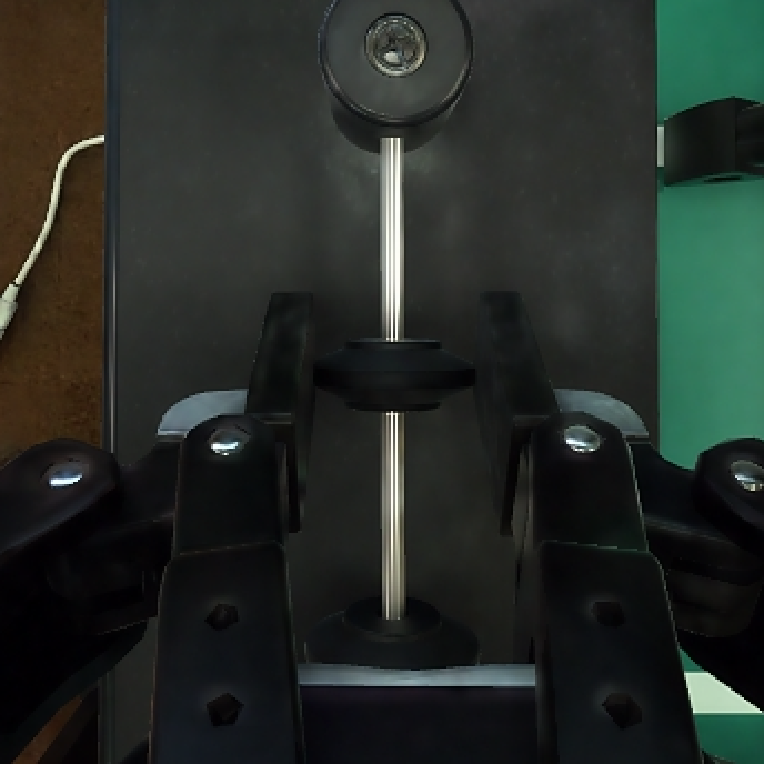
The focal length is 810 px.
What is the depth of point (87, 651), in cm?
9.9
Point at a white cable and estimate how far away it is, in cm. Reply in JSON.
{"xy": [7, 307], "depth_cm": 99.9}
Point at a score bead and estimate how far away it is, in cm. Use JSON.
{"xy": [411, 387], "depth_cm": 13.4}
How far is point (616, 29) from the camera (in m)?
0.17
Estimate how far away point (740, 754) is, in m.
0.28
